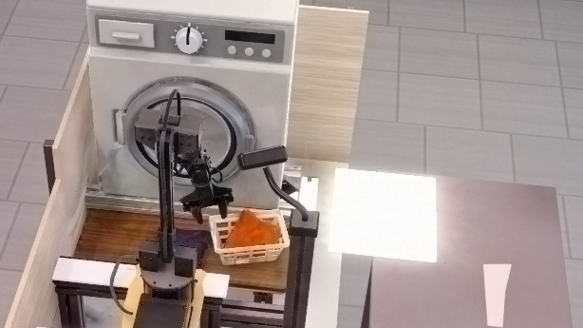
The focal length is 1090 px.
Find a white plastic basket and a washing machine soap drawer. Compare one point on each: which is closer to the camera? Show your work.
White plastic basket: pixel (216, 240), depth ~ 218.8 cm
Washing machine soap drawer: pixel (118, 28), depth ~ 197.9 cm
Depths: 197.9 < 218.8
Closer to the camera: washing machine soap drawer
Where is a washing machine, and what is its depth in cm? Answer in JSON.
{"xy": [233, 52], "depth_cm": 199.0}
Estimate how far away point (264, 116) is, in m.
2.075
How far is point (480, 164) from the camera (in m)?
3.769
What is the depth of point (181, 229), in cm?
224.9
